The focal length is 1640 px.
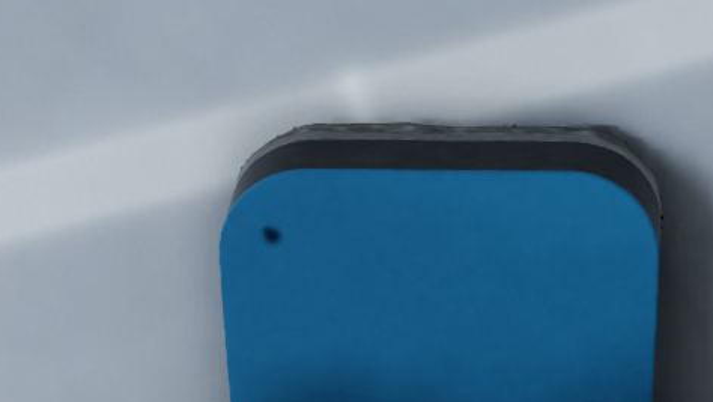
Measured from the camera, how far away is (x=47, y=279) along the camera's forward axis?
0.21 m

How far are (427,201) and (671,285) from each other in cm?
4.0

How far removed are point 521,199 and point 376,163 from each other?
0.65 inches

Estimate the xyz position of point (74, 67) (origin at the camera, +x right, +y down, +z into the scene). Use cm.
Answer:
(-3.3, -1.6, 20.1)

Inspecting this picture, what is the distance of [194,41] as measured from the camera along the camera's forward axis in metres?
0.20

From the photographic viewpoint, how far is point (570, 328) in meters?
0.18

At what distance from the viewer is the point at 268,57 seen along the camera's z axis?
0.20m

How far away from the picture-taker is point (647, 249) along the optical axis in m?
0.18

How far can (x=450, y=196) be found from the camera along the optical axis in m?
0.18

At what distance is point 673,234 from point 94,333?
0.07 metres

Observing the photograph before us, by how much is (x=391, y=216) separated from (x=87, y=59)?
0.148 ft

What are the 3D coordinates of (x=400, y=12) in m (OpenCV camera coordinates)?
(0.005, -0.022, 0.195)

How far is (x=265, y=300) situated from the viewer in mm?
185

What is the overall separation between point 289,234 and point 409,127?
0.070 feet

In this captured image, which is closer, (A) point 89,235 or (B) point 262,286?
(B) point 262,286

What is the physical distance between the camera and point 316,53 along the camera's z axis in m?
0.20

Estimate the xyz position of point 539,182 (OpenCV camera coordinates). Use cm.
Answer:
(2.0, -0.2, 17.7)

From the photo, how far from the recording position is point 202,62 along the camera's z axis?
199 millimetres
